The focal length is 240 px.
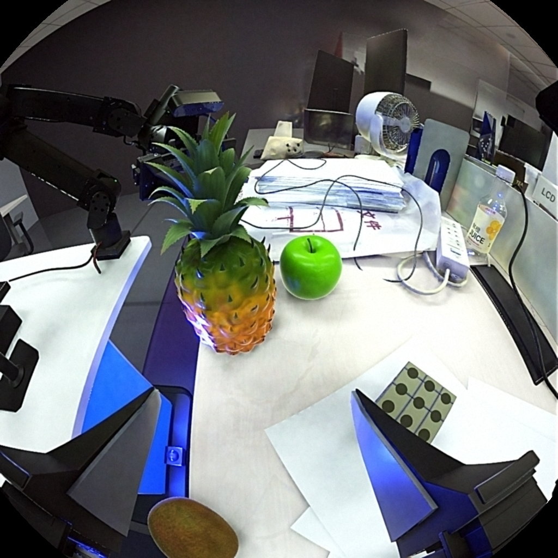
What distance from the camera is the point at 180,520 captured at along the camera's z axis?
92mm

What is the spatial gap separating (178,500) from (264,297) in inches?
7.36

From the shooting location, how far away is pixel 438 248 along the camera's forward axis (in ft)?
1.181

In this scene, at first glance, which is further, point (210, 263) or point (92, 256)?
point (92, 256)

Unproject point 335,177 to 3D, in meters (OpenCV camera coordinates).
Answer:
(0.117, -0.210, 0.463)

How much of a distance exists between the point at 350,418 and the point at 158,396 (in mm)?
179

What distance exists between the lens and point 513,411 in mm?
162

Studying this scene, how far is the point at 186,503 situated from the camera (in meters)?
0.112

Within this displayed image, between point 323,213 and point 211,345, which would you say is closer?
point 211,345

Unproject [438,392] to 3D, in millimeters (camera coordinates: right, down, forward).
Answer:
(131, 93, 152)

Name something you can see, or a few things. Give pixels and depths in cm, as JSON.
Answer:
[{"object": "white paper sheet", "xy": [511, 411], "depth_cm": 16.3}, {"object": "green apple", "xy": [302, 266], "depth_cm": 26.5}, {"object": "clear drink bottle", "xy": [475, 247], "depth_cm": 36.0}, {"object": "brown kiwi", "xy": [171, 521], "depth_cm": 9.0}]

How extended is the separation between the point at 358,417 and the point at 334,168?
0.532 m

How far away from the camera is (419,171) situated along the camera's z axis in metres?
0.471

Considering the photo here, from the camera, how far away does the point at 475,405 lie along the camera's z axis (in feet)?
0.591

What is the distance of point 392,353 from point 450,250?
21.9cm

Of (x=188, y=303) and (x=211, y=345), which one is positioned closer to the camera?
(x=188, y=303)

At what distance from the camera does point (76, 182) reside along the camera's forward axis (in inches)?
10.88

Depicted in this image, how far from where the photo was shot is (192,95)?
22.0 centimetres
